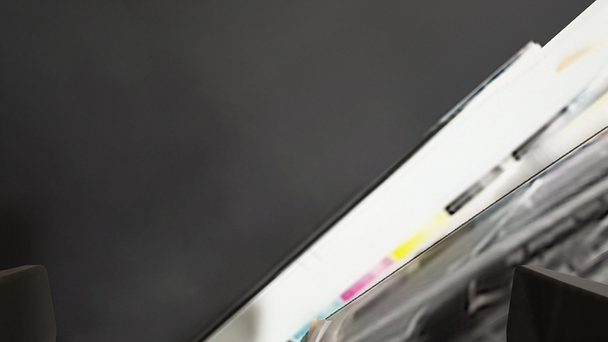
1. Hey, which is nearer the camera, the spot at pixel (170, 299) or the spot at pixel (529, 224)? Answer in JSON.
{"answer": "spot at pixel (529, 224)"}
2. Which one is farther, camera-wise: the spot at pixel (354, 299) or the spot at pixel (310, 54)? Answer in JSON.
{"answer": "spot at pixel (354, 299)"}
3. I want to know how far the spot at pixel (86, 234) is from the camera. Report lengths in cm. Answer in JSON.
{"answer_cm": 22.3}
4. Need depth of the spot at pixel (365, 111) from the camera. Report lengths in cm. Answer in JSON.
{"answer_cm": 20.7}
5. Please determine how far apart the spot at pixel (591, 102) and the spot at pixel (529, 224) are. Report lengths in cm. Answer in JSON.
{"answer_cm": 5.0}
